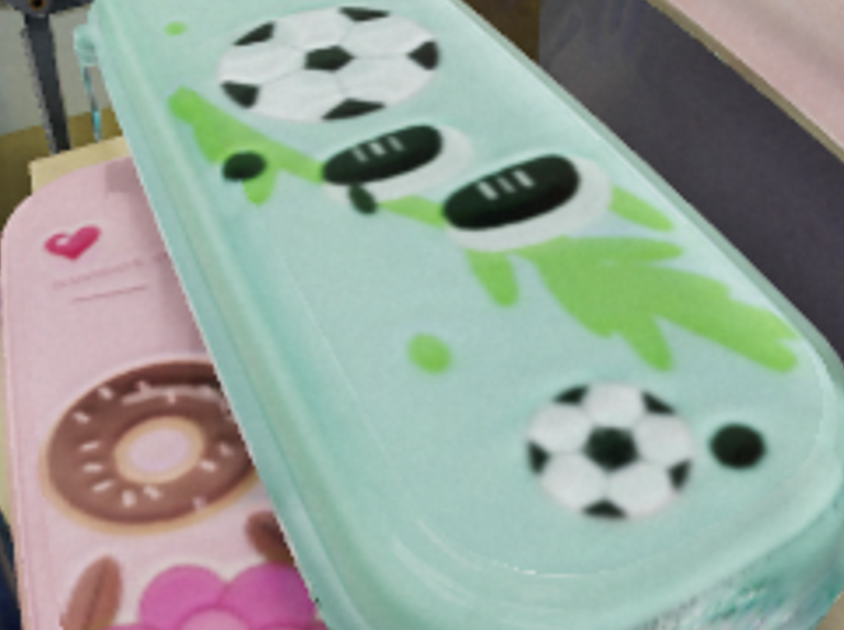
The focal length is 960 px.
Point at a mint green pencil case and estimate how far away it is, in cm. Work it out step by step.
Position in the image: (327, 155)
Opposite edges: (231, 406), (681, 196)
Size in the image = √((681 − 231)² + (406 − 196)²) = 497 px
Actual size ≈ 7.1 cm
Depth = focal length × actual size ÷ size in the image = 960 × 7.1 ÷ 497 = 13.7 cm
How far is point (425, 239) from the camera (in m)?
0.130
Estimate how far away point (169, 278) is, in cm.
21.8
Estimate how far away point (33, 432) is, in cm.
18.7
